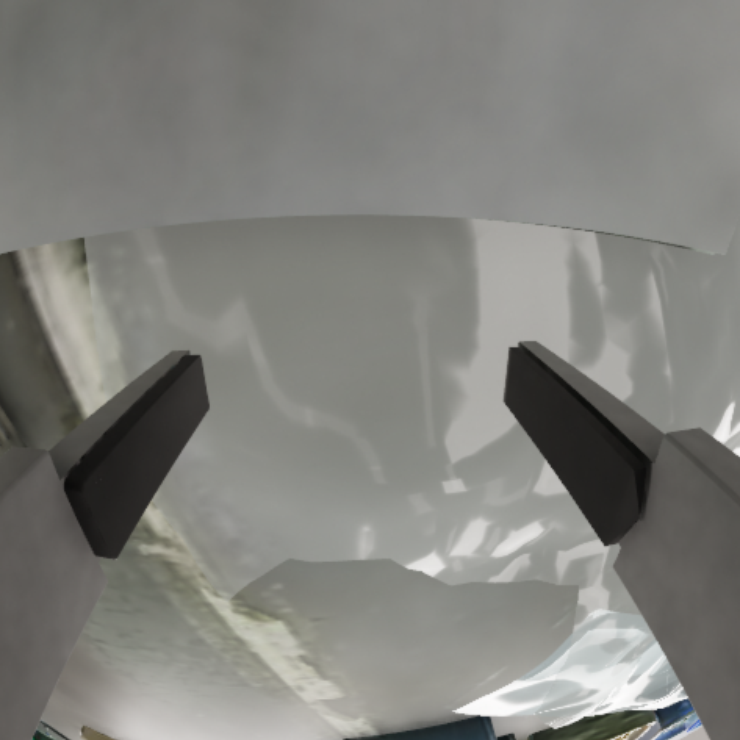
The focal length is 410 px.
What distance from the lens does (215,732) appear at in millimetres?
262

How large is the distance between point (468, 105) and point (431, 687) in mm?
311

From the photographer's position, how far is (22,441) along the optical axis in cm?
13.9

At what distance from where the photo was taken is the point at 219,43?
0.212 feet

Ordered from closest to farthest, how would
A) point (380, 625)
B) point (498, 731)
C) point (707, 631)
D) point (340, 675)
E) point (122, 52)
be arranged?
point (707, 631), point (122, 52), point (380, 625), point (340, 675), point (498, 731)

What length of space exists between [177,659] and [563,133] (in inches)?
12.78

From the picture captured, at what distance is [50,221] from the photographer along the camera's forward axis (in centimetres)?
8.5

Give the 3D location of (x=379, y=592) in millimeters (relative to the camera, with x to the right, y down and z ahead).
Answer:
(5, 105, 177)

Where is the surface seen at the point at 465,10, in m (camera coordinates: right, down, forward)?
(0.021, -0.076, 0.063)

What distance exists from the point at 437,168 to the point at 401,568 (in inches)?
6.29

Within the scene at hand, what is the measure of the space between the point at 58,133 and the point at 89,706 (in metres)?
0.509

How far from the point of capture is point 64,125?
70 millimetres

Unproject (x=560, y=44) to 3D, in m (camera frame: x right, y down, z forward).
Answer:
(0.044, -0.073, 0.066)

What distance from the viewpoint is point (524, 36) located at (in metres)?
0.066

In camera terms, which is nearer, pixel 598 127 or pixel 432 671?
pixel 598 127

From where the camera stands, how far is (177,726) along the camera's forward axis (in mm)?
262

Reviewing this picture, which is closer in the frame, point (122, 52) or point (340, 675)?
point (122, 52)

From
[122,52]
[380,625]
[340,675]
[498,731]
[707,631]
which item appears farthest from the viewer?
[498,731]

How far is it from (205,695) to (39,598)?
30.8cm

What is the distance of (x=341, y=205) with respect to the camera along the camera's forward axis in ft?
0.303

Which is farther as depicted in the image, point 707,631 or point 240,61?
point 240,61

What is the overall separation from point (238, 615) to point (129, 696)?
0.220m

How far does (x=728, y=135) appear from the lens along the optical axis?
0.246ft
